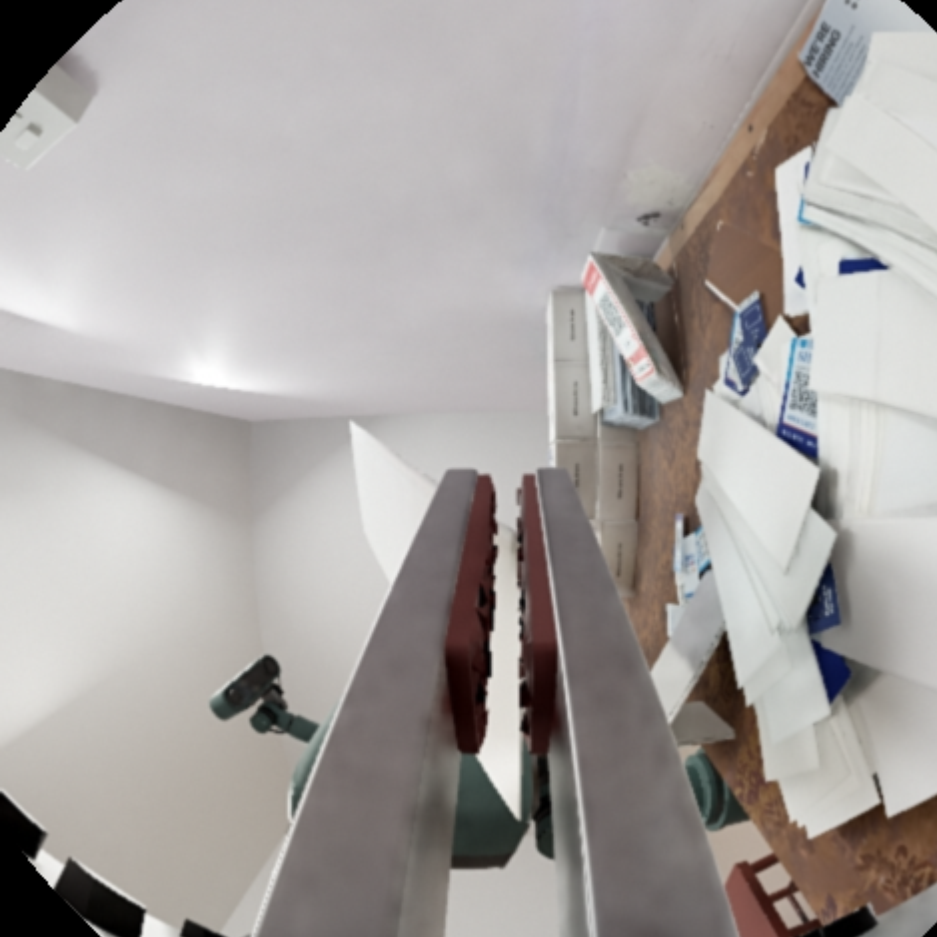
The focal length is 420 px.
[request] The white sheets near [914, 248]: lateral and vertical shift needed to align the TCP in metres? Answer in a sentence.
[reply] The planar move that aligns the end effector with the white sheets near [914, 248] is 0.226 m to the right and 0.102 m up.
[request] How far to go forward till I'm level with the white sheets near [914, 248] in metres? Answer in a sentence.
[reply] In the pointing direction, the distance still to close between the jaws and the white sheets near [914, 248] is 0.110 m.
